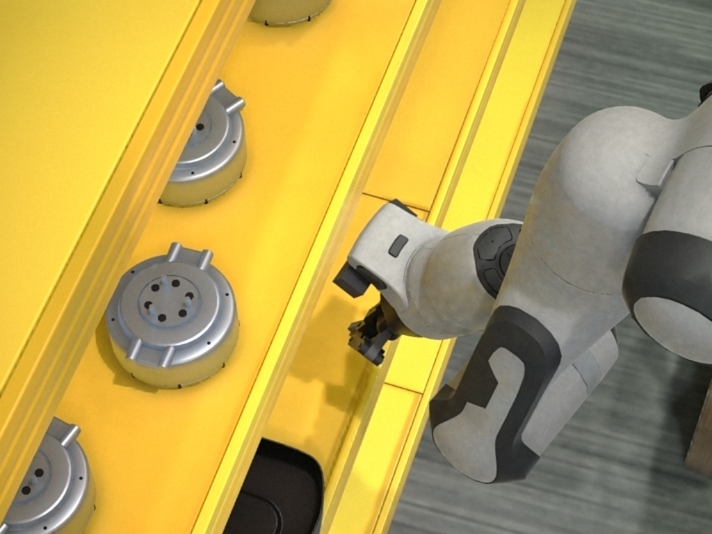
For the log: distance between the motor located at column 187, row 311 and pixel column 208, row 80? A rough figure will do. I'd say 0.3m.
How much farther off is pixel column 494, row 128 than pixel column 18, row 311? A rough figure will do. Pixel column 494, row 128 sits 1.6m further back.
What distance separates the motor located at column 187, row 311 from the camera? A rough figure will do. 1.2m or so.
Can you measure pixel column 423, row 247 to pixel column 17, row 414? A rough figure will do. approx 0.7m
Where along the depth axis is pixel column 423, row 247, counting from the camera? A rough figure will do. Approximately 1.5m.
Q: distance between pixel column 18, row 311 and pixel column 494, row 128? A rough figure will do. approx 1.6m
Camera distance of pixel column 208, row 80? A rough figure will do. It's roughly 0.9m from the lens.
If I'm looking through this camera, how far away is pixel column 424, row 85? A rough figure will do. Looks like 1.9m.
